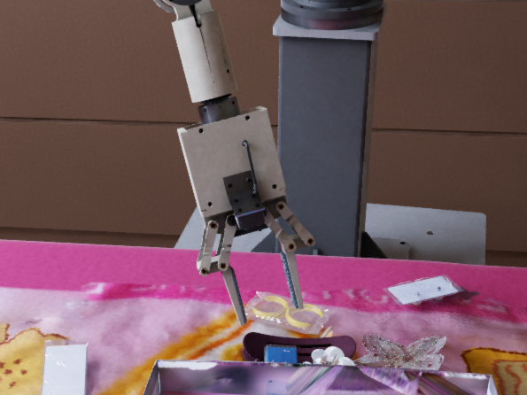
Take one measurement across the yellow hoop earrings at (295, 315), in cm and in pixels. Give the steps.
True span ~ 9.0 cm
Edge pixels: (247, 303), (324, 322)
Apparent span = sqrt((324 - 247)**2 + (322 - 303)**2) = 79 px
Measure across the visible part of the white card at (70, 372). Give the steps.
True span ~ 4.4 cm
Edge pixels: (42, 371), (86, 373)
Apparent span = sqrt((86 - 42)**2 + (373 - 371)**2) = 44 px
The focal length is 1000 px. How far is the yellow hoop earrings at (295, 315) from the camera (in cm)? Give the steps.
Distance from the camera = focal length * true span / apparent span = 1000 * 9.0 / 79 = 113.9 cm
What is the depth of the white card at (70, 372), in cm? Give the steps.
Distance from the camera = focal length * true span / apparent span = 1000 * 4.4 / 44 = 100.0 cm
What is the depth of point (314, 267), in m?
1.17
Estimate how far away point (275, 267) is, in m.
1.17
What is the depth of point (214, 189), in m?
0.91
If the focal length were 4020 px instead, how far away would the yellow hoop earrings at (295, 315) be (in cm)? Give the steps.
Distance from the camera = focal length * true span / apparent span = 4020 * 9.0 / 79 = 458.0 cm
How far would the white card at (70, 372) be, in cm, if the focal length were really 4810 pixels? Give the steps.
Distance from the camera = focal length * true span / apparent span = 4810 * 4.4 / 44 = 481.0 cm
